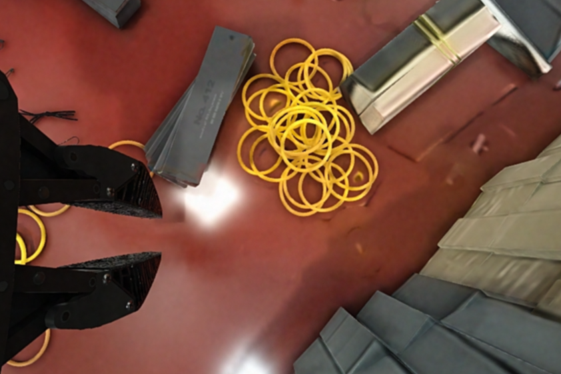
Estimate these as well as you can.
Q1. Before grasping the point at (333,81), does the gripper need to go left?
A1. No

Q2. How much space is there between your fingertips and the point at (296,373) (millimetres)? Leave out the unit.
A2. 154

Q3. Is the arm lined up on the point at (257,275), give or take 30 millimeters?
A3. No

Q4. Along the approach axis only, how far from the fingertips to the point at (333,81) (millimetres)? Leave out the unit.
A4. 64

